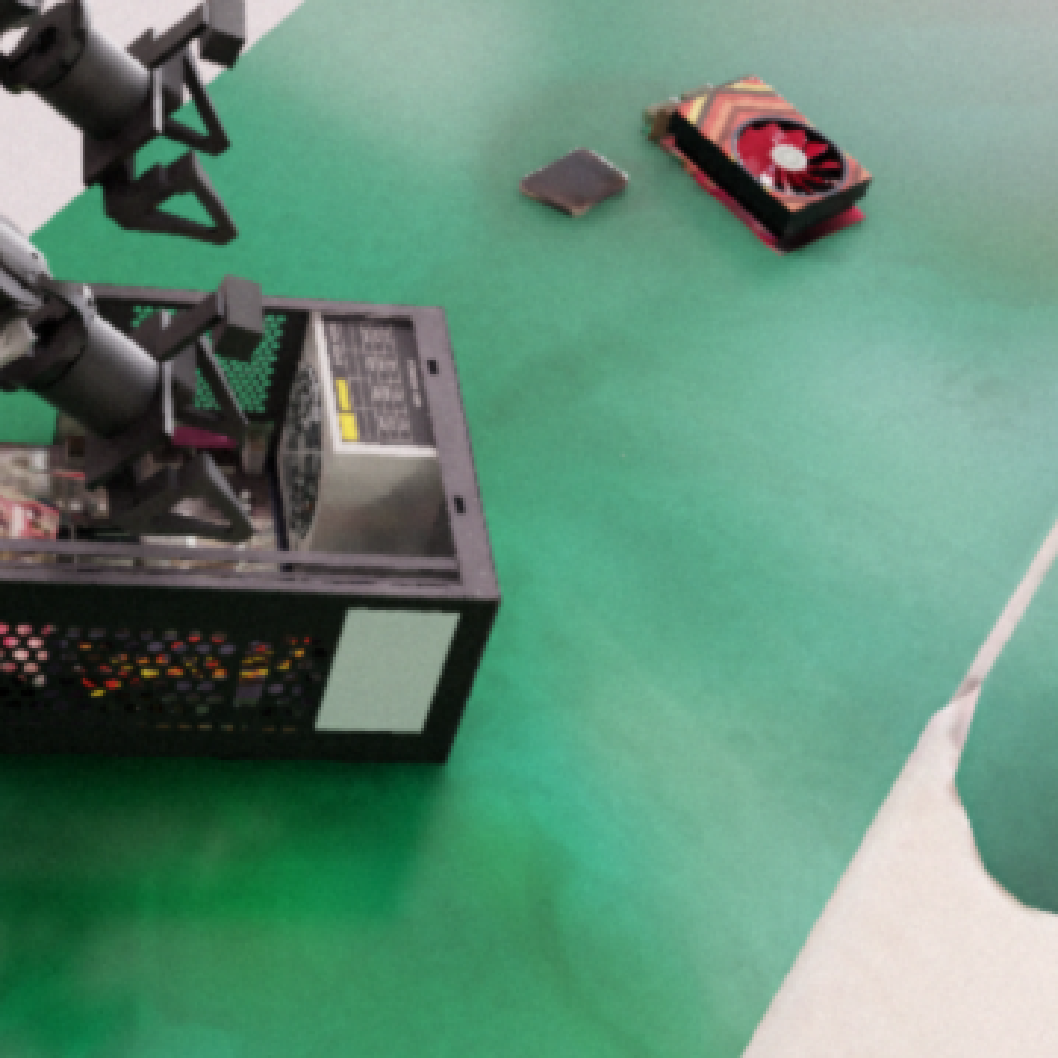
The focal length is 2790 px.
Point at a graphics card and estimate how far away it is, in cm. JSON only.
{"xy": [741, 139], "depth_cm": 237.1}
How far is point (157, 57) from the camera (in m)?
1.752
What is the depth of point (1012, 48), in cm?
260.4
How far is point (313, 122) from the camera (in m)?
2.311
